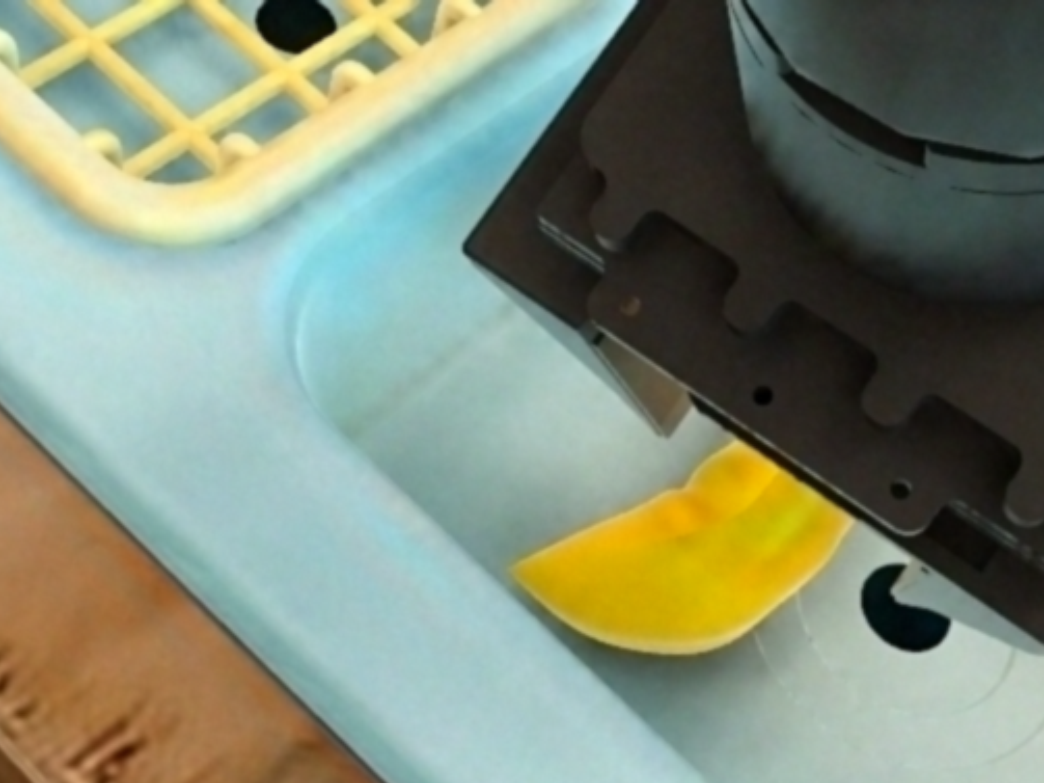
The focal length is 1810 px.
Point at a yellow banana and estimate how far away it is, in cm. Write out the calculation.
Pixel: (669, 545)
Edge pixels: (655, 498), (734, 639)
Apparent size = sqrt((734 - 655)**2 + (639 - 498)**2) = 162 px
True size ~ 2.8 cm
Distance = focal length * true size / apparent size = 1810 * 2.8 / 162 = 31.3 cm
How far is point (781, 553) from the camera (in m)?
0.308
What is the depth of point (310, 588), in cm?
25.0
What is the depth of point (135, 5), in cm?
35.5
